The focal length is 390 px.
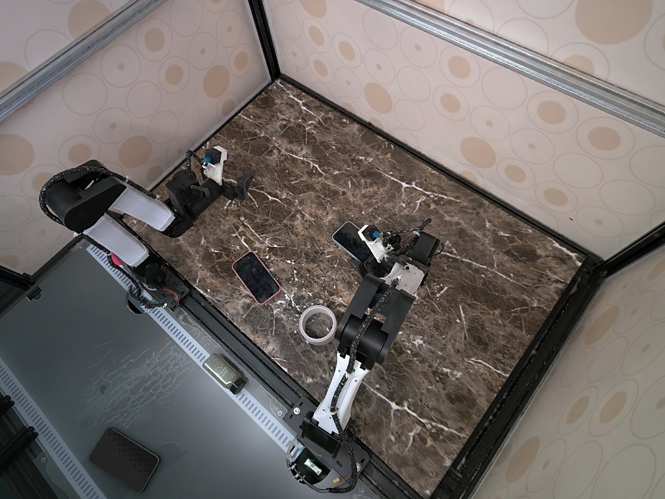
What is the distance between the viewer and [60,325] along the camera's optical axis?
3.475ft

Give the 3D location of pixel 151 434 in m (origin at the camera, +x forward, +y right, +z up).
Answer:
(0.926, -0.426, -0.435)

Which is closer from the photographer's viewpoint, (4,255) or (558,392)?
(558,392)

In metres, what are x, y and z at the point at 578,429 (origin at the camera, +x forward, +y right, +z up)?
(0.643, 0.403, -0.294)

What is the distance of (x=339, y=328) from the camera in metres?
0.64

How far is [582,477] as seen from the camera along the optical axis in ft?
1.77

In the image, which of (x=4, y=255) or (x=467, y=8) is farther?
(x=4, y=255)

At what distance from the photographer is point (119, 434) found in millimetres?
923

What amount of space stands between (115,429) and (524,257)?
1096 mm

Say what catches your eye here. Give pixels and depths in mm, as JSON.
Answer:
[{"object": "phone", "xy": [112, 455], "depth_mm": 905}]

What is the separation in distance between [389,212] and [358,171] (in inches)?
6.55

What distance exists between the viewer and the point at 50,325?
1061mm

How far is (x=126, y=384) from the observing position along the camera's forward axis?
978 mm

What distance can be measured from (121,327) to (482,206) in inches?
40.63

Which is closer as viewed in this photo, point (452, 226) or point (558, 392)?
point (558, 392)

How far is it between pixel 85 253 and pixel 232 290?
1.538 feet

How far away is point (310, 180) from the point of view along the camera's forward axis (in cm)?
118.2

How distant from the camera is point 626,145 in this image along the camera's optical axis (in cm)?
76.0
